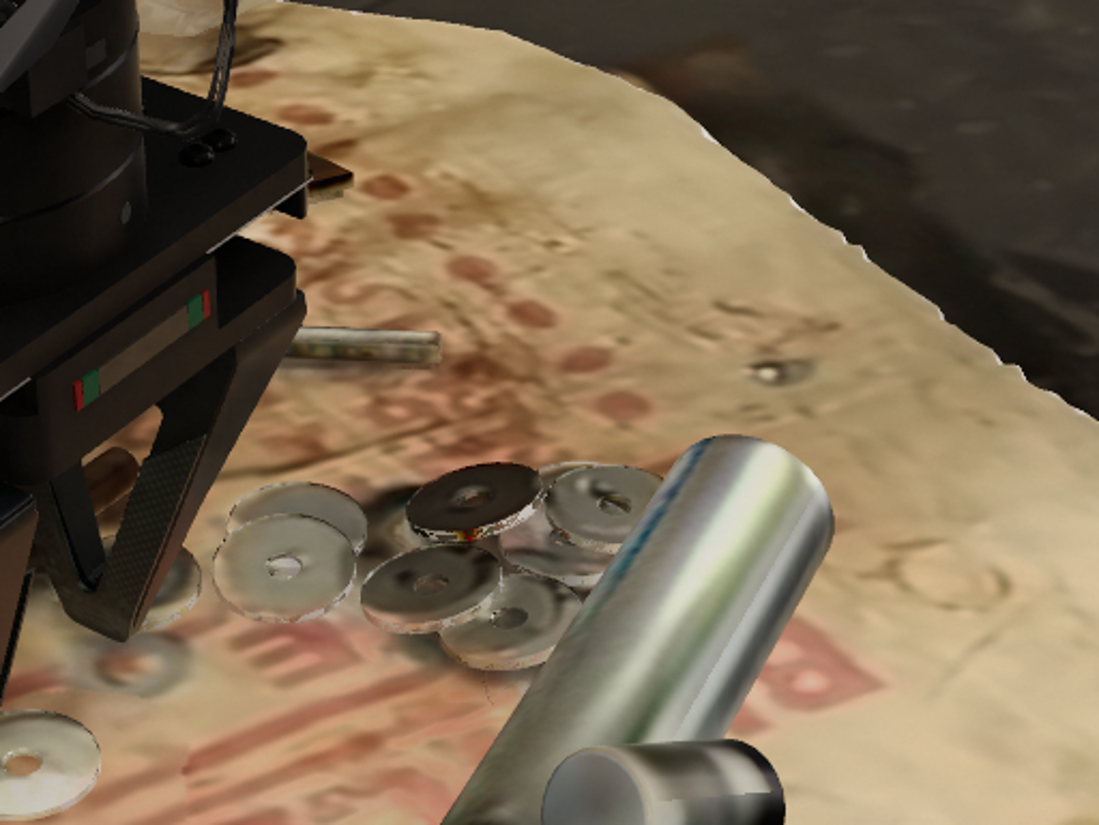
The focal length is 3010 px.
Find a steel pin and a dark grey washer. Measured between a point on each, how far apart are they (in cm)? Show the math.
Steel pin: at (314, 344), depth ~ 65.4 cm
Dark grey washer: at (511, 482), depth ~ 61.2 cm
Difference across the image ~ 5.2 cm
Depth difference = 65.4 - 61.2 = 4.2 cm
Straight-line distance = sqrt(difference across the image**2 + depth difference**2) = sqrt(5.2**2 + 4.2**2) = 6.7 cm
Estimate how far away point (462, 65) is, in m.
0.770
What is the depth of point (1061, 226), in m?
0.733
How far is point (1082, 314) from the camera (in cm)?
70.1
